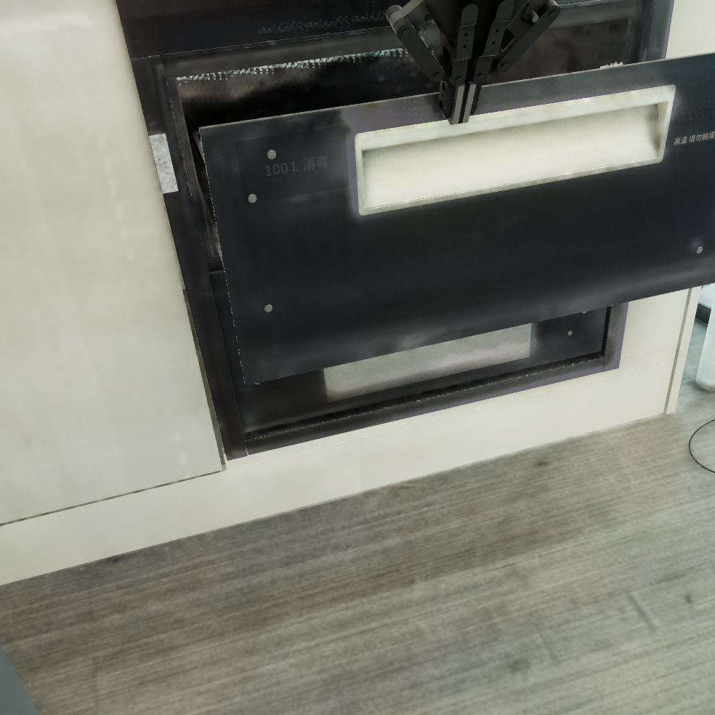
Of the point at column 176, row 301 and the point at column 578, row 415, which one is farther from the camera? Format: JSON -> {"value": "point at column 578, row 415"}
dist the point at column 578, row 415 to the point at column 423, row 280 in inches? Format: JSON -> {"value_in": 23.1}
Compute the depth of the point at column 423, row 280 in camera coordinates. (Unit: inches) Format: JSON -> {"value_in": 27.6}
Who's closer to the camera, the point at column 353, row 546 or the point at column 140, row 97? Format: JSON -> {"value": "point at column 140, row 97"}
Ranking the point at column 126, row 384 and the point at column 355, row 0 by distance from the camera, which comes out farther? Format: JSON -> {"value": "point at column 126, row 384"}
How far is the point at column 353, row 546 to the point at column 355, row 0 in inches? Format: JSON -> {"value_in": 26.9}
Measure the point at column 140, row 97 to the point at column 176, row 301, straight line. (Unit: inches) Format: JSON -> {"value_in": 9.2}
